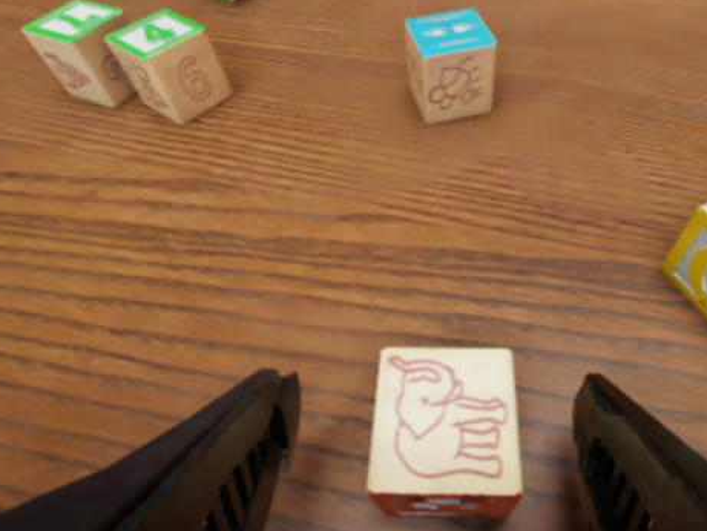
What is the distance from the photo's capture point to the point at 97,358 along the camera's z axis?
0.501ft

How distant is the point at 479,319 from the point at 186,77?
159 millimetres

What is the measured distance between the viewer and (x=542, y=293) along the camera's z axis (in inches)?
5.33

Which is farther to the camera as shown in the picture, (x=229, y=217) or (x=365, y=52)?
(x=365, y=52)

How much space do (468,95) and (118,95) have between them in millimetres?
157

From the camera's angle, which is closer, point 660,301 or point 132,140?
point 660,301

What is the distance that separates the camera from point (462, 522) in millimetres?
104

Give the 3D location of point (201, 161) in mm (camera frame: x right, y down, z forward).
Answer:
(-59, -42, 201)

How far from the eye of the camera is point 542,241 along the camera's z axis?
14.7cm

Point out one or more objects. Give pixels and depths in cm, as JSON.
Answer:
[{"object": "cube", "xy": [473, 442], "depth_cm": 8.6}]

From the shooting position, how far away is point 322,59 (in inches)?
9.30

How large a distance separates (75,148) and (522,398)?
20.7 centimetres

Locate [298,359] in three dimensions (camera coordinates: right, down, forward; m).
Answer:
(-0.015, 0.028, 0.139)

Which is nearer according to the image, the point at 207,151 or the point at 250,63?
the point at 207,151

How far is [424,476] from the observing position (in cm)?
8.4

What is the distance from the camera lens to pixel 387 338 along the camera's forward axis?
0.450ft

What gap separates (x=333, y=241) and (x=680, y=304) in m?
0.115

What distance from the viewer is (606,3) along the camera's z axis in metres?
0.232
